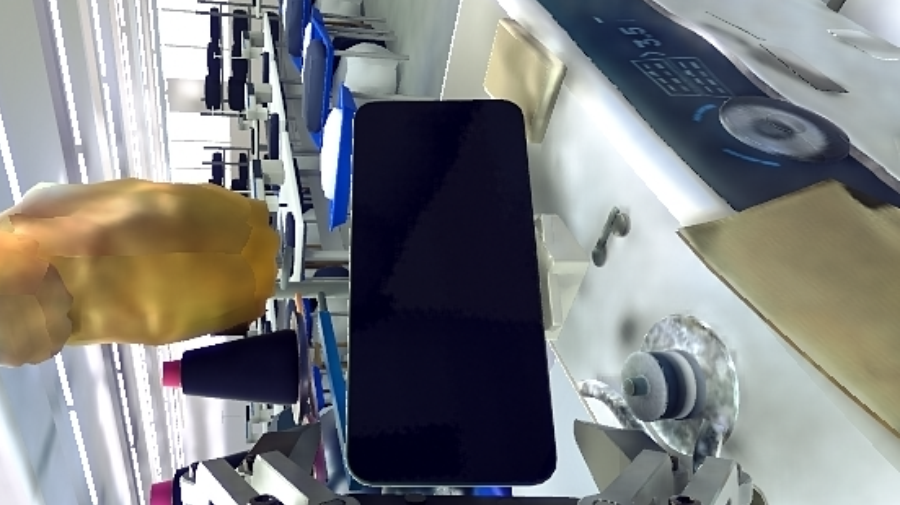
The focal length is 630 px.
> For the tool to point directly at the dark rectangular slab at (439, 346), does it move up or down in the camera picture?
Up
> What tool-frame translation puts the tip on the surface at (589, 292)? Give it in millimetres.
56 mm to the right; 47 mm up; 21 mm forward
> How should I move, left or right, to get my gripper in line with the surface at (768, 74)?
Right
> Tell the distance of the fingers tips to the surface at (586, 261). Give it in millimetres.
~83 mm
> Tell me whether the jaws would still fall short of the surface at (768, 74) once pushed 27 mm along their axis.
Yes
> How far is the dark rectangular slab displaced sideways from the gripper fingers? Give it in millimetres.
2 mm to the left
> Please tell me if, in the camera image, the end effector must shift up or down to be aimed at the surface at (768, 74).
Up
